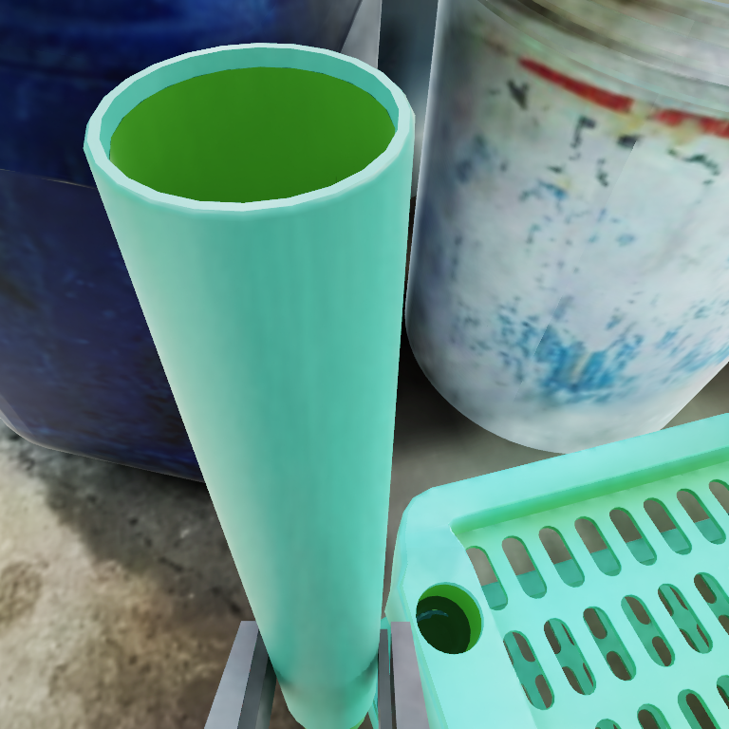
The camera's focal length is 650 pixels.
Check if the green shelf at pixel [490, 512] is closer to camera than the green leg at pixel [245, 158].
No
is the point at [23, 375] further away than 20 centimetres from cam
Yes
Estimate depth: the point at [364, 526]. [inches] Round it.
Somewhere near 3 inches.
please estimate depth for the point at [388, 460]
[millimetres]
I'd estimate 75 millimetres.
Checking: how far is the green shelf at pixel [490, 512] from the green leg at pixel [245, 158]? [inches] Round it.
It's about 8 inches.
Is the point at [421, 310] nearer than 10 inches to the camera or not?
No
